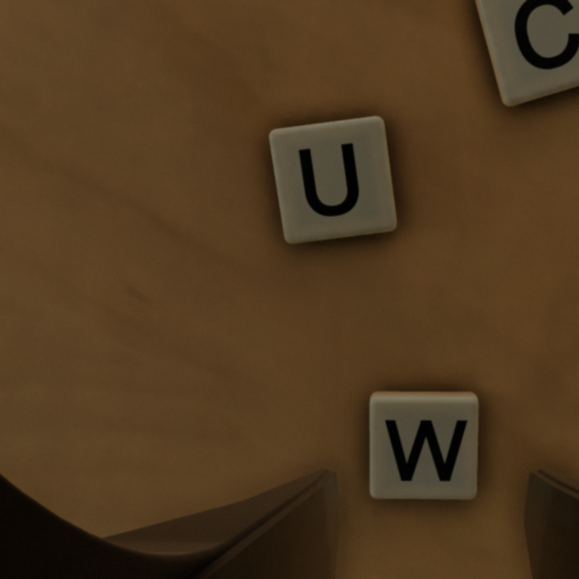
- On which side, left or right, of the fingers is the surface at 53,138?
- left
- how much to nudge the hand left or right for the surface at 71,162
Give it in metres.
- About 0.060 metres left, I think.
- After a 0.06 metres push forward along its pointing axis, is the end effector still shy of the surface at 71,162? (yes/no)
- no
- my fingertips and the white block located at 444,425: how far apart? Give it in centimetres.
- approx 1.5 centimetres
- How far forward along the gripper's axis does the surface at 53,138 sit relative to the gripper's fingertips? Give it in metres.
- About 0.038 metres, forward only.
